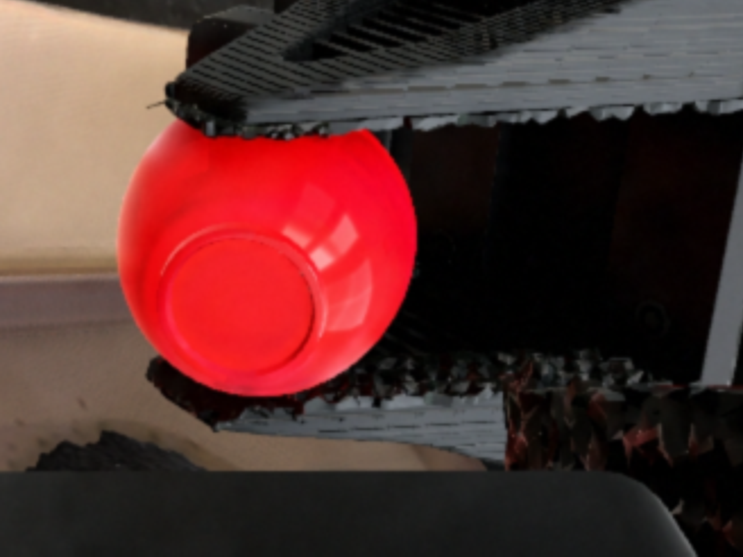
- claw alignment to the red container seen at 248,232: 3 millimetres to the right and 10 millimetres up.
- lateral gap from the fingertips to pixel 75,442: 60 millimetres to the left.
- offset to pixel 361,250, gripper frame: 17 millimetres to the right, 6 millimetres up and 48 millimetres forward.
